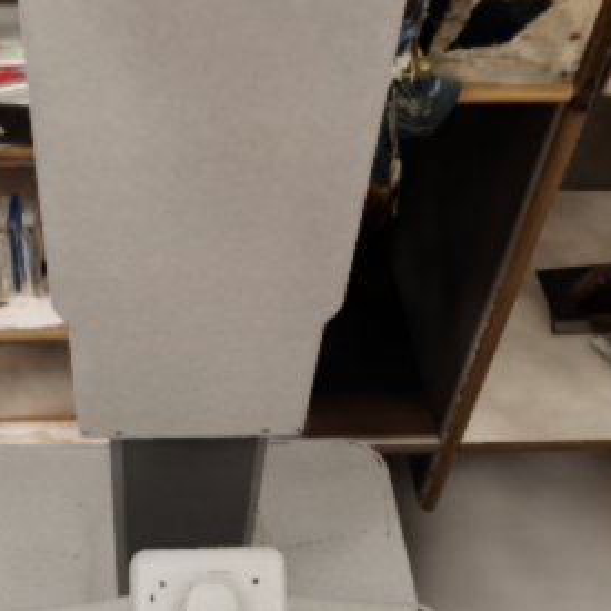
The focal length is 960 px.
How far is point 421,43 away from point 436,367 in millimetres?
547

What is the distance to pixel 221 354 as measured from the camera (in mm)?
627

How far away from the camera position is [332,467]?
1.113 m

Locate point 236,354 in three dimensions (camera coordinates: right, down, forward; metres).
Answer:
(-0.046, 0.033, 0.629)

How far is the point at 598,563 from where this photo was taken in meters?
1.349

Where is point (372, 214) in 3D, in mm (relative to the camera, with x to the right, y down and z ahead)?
(62, -86, 946)

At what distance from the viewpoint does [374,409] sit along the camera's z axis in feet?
4.324

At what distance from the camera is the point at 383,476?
1.111 metres

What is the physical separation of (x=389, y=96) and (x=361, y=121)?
14.71 inches

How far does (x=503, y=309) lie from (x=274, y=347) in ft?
1.723

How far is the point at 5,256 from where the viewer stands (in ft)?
3.369

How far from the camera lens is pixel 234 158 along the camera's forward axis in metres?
0.521

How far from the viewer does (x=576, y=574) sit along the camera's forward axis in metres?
1.331

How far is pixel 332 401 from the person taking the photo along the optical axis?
4.331 feet

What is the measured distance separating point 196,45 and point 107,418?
29.0cm

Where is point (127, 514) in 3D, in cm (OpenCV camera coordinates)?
(-14.7, 17.3, 77.4)
